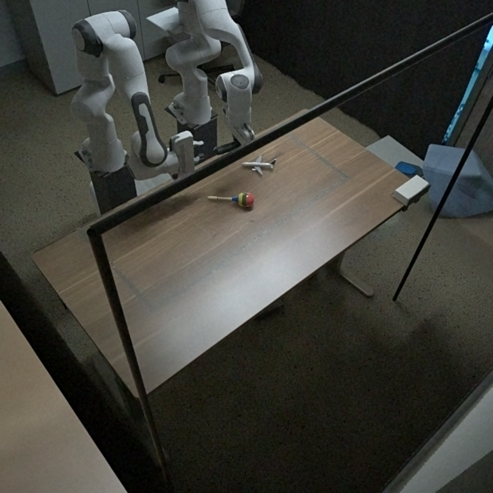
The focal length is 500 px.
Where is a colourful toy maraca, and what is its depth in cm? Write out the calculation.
Location: (246, 199)
Edge pixels: (207, 199), (254, 199)
Size in the image = 254 − 207 = 47 px
Actual size ≈ 19.4 cm
Depth = focal length × actual size ÷ size in the image = 500 × 19.4 ÷ 47 = 206.4 cm
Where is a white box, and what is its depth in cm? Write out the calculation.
Location: (418, 188)
Edge pixels: (405, 182), (417, 198)
Size in the image = √((417 − 405)² + (198 − 182)²) = 20 px
Actual size ≈ 8.5 cm
Depth = focal length × actual size ÷ size in the image = 500 × 8.5 ÷ 20 = 212.5 cm
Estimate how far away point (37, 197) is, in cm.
320.8
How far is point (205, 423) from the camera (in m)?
2.343
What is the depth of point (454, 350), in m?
2.639
